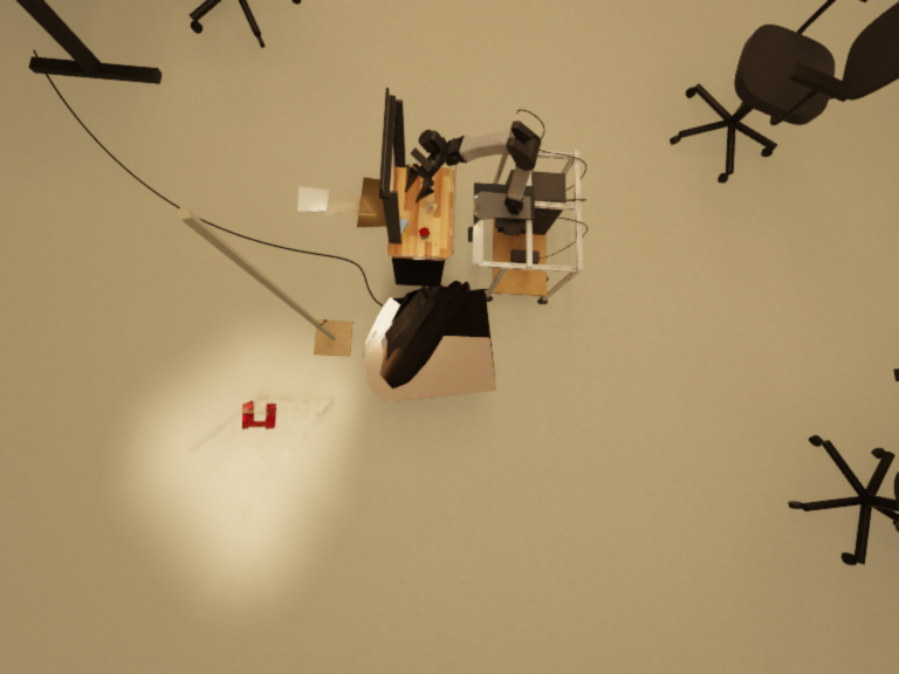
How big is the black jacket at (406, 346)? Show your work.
True span ≈ 43.9 cm
Endpoints: (386, 381), (442, 284)
Span in the image = √((442 − 386)² + (381 − 284)²) = 112 px
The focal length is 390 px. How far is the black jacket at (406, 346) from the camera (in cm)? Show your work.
Depth = focal length × true span ÷ span in the image = 390 × 43.9 ÷ 112 = 152.9 cm
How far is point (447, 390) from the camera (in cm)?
151.8
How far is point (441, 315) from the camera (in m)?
1.543
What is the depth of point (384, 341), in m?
1.522
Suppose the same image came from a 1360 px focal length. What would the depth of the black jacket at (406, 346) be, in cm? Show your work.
Depth = focal length × true span ÷ span in the image = 1360 × 43.9 ÷ 112 = 533.1 cm
